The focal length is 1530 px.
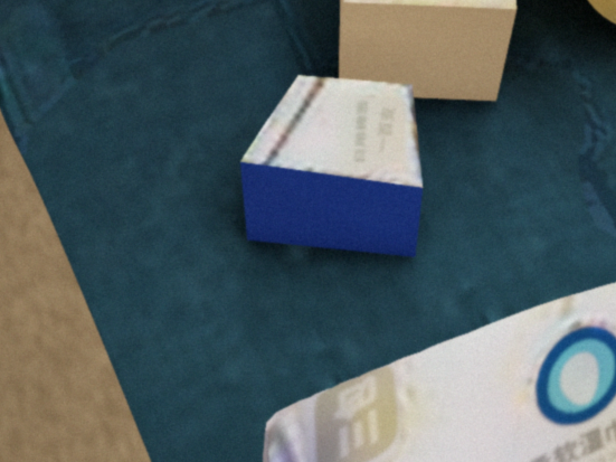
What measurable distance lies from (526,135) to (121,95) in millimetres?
183

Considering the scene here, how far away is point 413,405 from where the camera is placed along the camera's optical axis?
20.01 inches

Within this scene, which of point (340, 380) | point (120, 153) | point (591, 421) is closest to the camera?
point (591, 421)

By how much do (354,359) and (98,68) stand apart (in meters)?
0.183

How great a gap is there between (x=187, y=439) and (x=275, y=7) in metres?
0.216

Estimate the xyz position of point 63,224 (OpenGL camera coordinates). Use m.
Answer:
(-0.105, 0.003, -0.655)

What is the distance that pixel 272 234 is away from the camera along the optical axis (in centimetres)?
64.8

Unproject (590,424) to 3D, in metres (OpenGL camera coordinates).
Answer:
(0.094, -0.064, -0.504)

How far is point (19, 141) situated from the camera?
67.5 cm

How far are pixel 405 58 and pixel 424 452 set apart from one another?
0.718 feet

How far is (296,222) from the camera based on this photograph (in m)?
0.639

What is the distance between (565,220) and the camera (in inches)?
26.04

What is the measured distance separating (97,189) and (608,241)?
8.76 inches

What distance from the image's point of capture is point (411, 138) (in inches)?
24.67

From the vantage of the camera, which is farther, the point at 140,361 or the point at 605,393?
the point at 140,361

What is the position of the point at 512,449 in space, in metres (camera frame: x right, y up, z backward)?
(0.067, -0.072, -0.500)

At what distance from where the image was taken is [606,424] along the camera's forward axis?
0.504 m

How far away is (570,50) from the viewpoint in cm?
70.4

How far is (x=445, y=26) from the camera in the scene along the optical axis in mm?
641

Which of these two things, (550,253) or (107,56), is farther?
(107,56)

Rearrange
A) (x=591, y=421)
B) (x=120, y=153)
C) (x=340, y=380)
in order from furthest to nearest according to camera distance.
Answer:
(x=120, y=153) > (x=340, y=380) > (x=591, y=421)

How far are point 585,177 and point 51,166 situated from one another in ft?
0.769

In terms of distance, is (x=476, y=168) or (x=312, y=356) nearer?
(x=312, y=356)
